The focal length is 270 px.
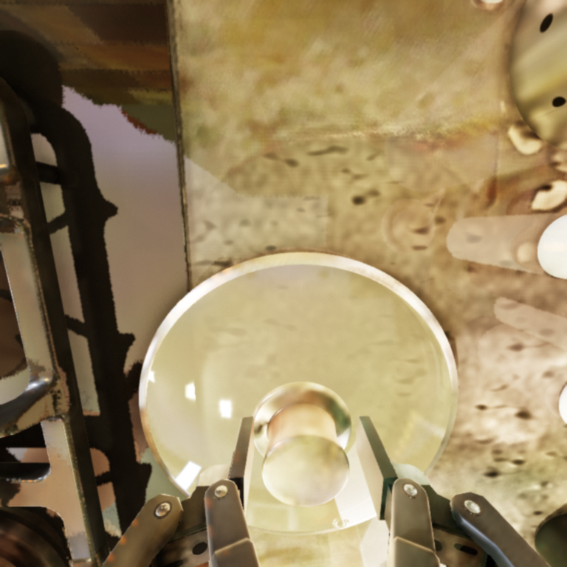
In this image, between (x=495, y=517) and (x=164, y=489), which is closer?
(x=495, y=517)

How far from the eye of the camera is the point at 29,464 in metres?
0.167

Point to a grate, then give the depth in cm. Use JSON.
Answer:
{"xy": [23, 483], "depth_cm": 15.8}

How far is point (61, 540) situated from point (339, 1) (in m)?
0.390

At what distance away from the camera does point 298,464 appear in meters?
0.122

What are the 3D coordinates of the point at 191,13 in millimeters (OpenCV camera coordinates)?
(-46, -135, 136)

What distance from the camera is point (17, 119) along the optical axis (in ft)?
0.400

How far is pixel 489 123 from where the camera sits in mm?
145

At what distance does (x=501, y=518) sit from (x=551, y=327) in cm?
13.3

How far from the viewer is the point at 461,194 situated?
6.01 inches

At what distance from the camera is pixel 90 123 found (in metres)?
0.142

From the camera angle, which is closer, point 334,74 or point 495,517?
point 495,517

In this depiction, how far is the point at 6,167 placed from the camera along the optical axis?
12.0 cm

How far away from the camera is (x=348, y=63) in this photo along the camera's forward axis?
14.0 centimetres

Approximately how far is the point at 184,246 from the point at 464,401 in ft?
0.666

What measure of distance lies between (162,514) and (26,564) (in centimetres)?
23.0

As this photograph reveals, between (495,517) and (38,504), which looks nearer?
(495,517)

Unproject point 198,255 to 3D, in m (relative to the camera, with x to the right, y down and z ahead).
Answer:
(-0.050, -0.016, 0.161)
